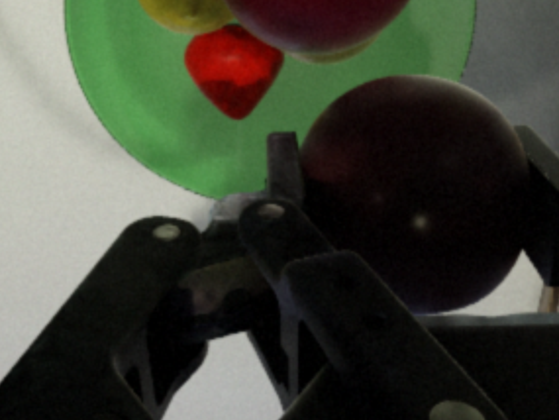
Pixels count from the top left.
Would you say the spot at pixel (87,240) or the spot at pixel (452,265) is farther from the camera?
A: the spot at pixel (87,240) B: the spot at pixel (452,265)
A: the spot at pixel (87,240)

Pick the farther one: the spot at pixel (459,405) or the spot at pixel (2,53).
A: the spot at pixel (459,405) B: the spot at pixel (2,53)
B: the spot at pixel (2,53)

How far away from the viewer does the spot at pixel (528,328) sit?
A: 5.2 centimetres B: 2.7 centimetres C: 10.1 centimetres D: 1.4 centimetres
C: 10.1 centimetres

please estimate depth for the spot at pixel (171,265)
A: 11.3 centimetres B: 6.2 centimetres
A: 11.3 centimetres

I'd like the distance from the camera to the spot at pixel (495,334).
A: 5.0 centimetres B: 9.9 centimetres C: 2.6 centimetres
B: 9.9 centimetres

